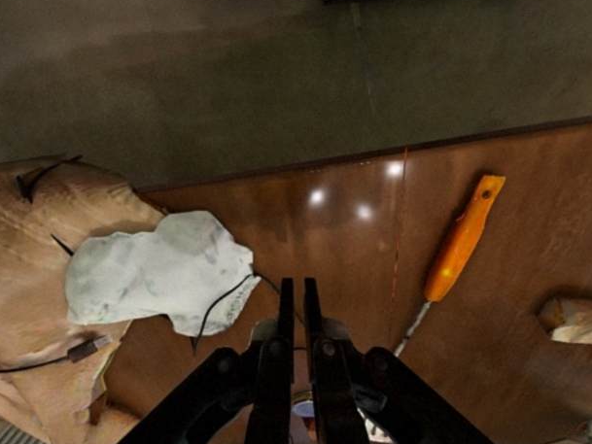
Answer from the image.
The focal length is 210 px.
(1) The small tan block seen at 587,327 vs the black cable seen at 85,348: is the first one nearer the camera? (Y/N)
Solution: Y
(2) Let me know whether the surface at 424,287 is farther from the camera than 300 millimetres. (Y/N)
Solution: N
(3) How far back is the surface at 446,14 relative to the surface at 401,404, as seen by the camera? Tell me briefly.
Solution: 604 millimetres more distance.
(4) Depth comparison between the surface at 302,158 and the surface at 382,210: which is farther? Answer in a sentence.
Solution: The surface at 302,158 is further away.
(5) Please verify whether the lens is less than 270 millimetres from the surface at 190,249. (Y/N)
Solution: Y
